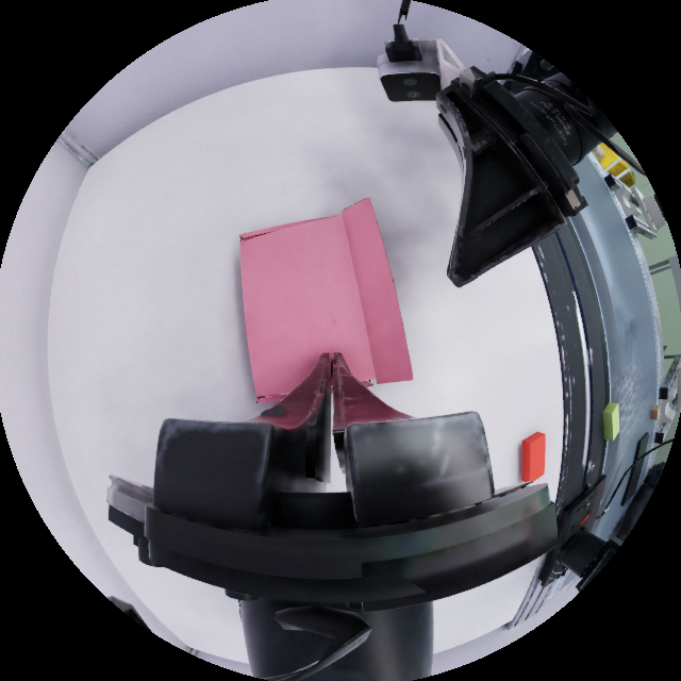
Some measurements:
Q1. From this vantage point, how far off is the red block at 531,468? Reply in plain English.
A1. The estimated depth of the red block at 531,468 from the camera is 6.3 in.

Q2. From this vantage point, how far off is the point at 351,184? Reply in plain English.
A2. The estimated depth of the point at 351,184 from the camera is 7.7 in.

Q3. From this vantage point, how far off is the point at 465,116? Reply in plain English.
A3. The estimated depth of the point at 465,116 from the camera is 3.2 in.

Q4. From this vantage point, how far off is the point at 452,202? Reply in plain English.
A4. The estimated depth of the point at 452,202 from the camera is 7.7 in.

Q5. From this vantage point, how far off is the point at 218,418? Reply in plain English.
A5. The estimated depth of the point at 218,418 from the camera is 6.9 in.

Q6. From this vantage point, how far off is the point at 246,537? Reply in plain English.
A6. The estimated depth of the point at 246,537 from the camera is 0.7 in.

